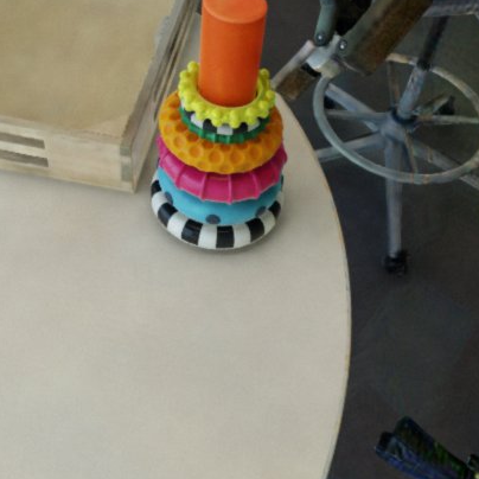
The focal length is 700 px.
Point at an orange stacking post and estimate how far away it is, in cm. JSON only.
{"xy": [237, 29], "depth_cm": 41.7}
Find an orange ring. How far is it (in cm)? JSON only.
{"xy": [177, 134], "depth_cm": 47.7}
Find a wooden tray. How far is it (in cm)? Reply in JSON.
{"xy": [66, 58], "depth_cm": 64.1}
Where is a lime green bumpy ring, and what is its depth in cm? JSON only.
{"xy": [224, 115], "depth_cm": 45.8}
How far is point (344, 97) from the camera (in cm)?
209.6
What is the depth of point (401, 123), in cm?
187.7
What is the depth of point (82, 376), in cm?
46.6
